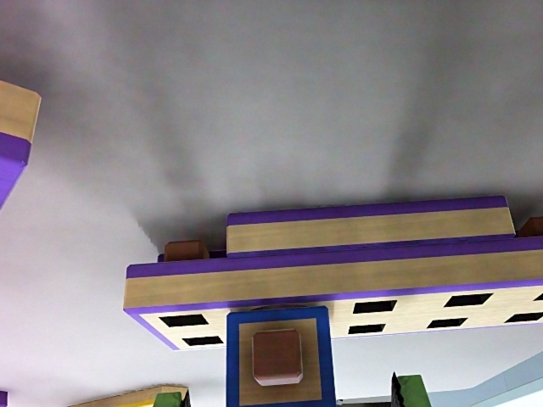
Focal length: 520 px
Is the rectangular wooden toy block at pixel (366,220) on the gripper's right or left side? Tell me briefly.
Right for the rectangular wooden toy block at pixel (366,220).

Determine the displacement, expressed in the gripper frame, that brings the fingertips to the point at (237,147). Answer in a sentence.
0.6 inches left, 2.9 inches up and 0.6 inches forward to get there.

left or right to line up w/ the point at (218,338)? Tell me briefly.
Left, no doubt.

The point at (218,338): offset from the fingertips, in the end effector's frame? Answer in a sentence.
The fingertips will meet the point at (218,338) after a gripper-frame move of 1.2 inches left, 0.6 inches down and 2.3 inches forward.

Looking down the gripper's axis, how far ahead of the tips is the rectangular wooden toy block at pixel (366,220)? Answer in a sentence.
That'd be 1.4 inches.

